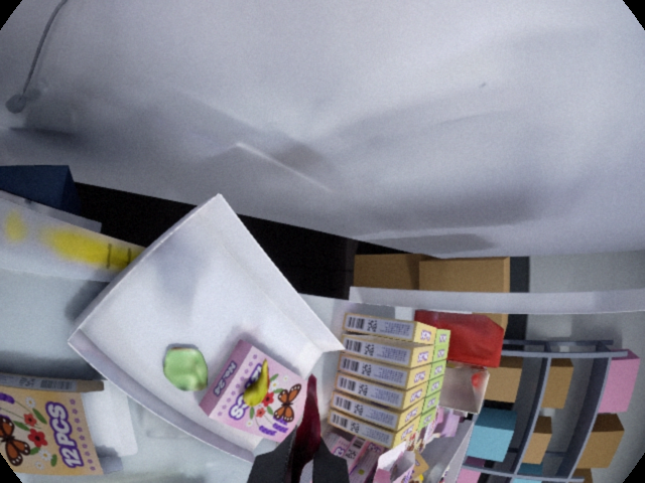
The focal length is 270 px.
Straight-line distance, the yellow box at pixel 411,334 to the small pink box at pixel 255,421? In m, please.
Around 0.159 m, point to point.
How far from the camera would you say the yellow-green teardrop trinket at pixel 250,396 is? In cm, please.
Looks like 16.4 cm.
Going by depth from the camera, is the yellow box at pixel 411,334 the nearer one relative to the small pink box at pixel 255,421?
No.
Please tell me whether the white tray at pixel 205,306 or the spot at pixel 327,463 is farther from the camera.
the white tray at pixel 205,306
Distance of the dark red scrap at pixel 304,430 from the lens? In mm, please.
Looks like 88 mm.
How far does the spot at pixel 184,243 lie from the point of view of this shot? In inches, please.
6.6 in, roughly.
